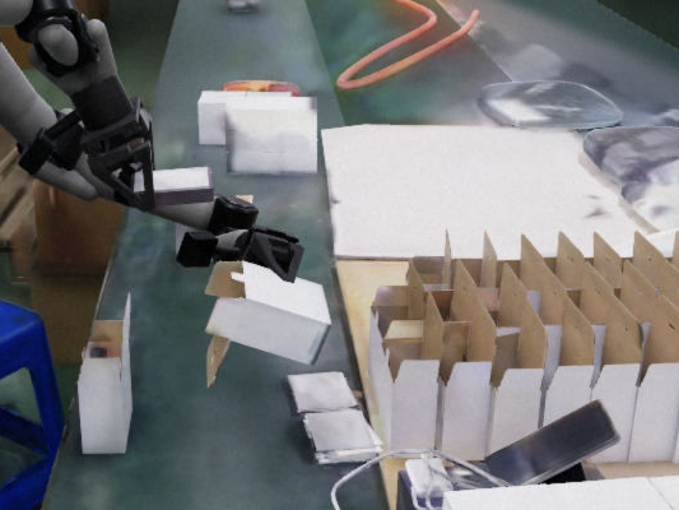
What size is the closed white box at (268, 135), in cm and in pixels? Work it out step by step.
Physical size ≈ 19.3 cm
Opposite edges: (225, 135), (317, 135)
Apparent size = 317 - 225 = 92 px
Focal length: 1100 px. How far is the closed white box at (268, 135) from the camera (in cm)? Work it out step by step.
Depth = focal length · physical size / apparent size = 1100 · 19.3 / 92 = 230.8 cm
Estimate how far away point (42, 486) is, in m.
2.445
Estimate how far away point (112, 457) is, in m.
1.355
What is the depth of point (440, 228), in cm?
202.6
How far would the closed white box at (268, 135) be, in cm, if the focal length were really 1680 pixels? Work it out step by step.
Depth = focal length · physical size / apparent size = 1680 · 19.3 / 92 = 352.4 cm
